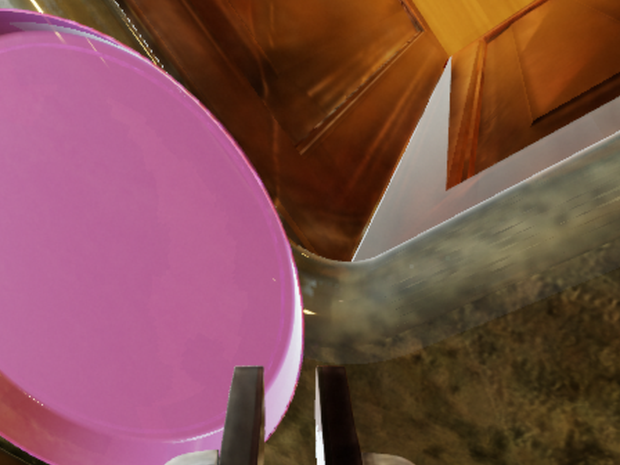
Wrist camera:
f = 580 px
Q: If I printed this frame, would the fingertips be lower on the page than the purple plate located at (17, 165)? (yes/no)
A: yes
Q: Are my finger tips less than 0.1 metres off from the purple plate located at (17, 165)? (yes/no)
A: no
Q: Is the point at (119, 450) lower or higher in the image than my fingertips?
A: lower
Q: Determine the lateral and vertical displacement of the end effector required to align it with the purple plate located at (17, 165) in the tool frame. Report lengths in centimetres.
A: left by 10.0 centimetres, then up by 3.4 centimetres
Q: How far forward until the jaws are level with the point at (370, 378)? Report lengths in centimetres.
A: 5.3 centimetres
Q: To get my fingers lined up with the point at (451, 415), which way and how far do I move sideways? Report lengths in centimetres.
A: right by 5.5 centimetres
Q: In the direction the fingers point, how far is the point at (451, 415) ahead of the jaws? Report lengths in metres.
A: 0.045 metres
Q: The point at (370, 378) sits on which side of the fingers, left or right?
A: right
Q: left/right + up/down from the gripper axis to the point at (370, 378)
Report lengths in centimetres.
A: right by 2.9 centimetres, then down by 3.2 centimetres
